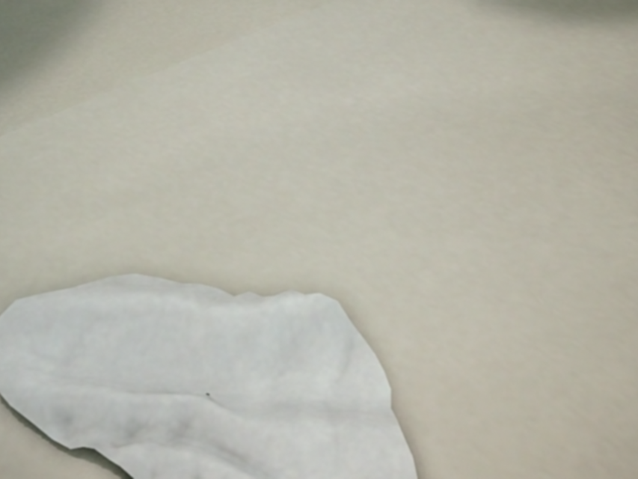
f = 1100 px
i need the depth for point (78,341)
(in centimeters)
25.5 centimetres

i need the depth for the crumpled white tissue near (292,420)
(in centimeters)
23.3 centimetres

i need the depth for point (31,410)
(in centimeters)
24.0 centimetres

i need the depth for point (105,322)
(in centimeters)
25.6 centimetres

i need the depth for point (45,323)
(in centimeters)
25.5 centimetres

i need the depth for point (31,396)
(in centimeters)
24.1 centimetres

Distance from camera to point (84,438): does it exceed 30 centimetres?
No

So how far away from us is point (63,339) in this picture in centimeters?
25.4 centimetres

